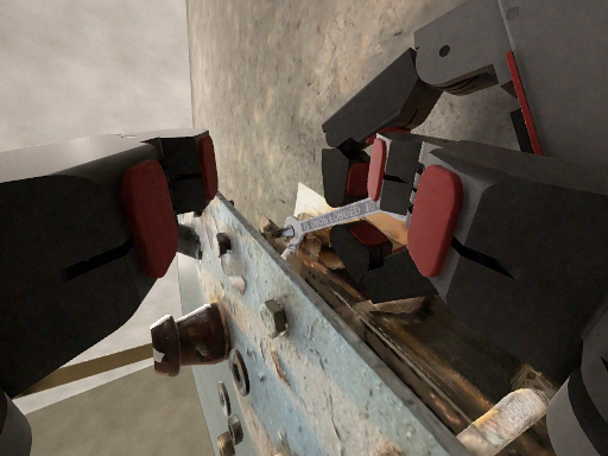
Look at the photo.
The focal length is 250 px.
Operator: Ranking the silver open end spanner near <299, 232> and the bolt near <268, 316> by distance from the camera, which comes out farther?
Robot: silver open end spanner
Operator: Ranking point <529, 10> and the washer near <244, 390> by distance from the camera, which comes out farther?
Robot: washer near <244, 390>
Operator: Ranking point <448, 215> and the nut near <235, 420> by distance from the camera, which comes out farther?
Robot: nut near <235, 420>
